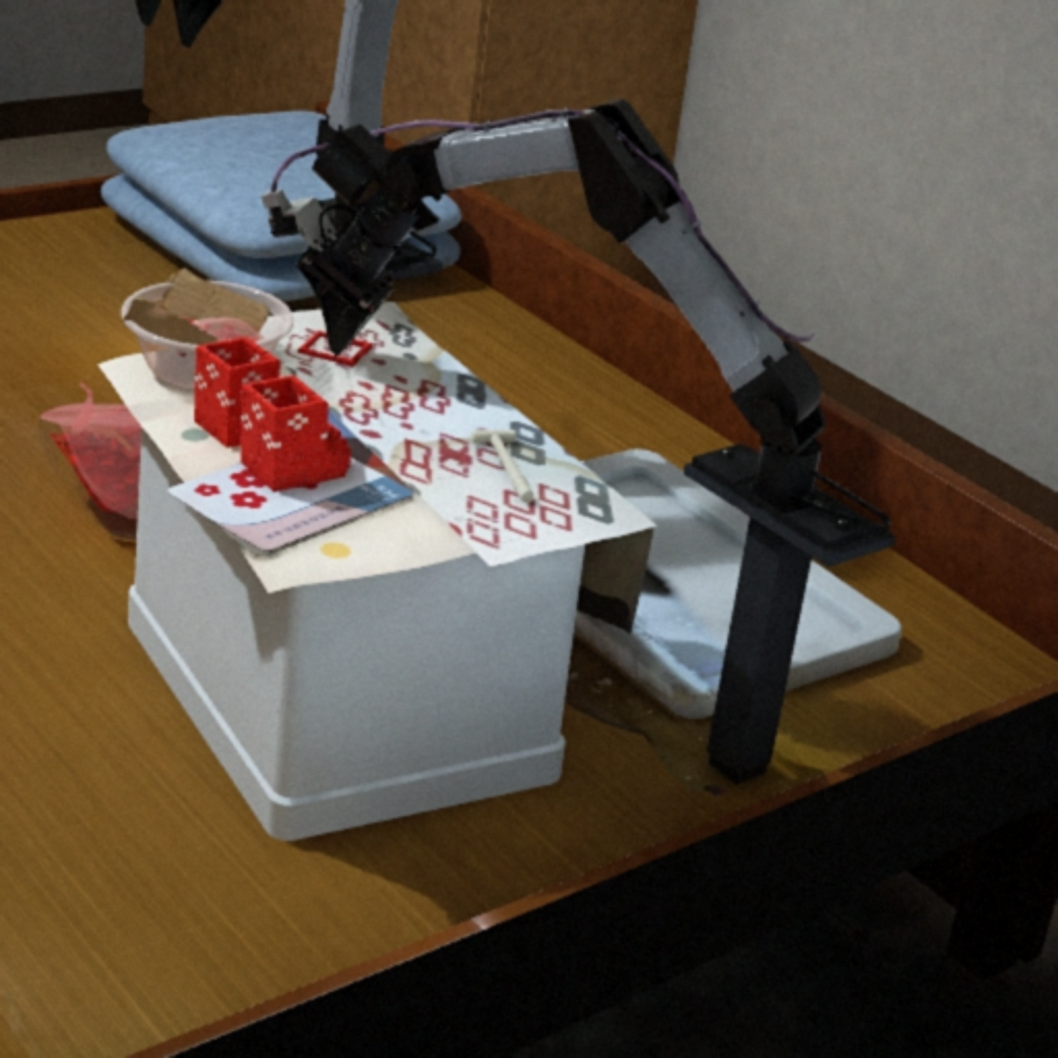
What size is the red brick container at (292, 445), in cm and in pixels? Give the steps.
Physical span ≈ 11.4 cm
Edges: (278, 378), (301, 485)
Span in the image = √((301 - 278)² + (485 - 378)²) = 109 px
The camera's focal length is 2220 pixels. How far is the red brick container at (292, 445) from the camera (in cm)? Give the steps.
Depth = focal length · physical span / span in the image = 2220 · 11.4 / 109 = 232.2 cm
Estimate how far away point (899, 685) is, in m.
2.73
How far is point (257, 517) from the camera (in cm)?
222.1
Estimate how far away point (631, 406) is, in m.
3.35
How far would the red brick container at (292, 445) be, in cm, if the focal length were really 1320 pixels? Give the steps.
Depth = focal length · physical span / span in the image = 1320 · 11.4 / 109 = 138.1 cm
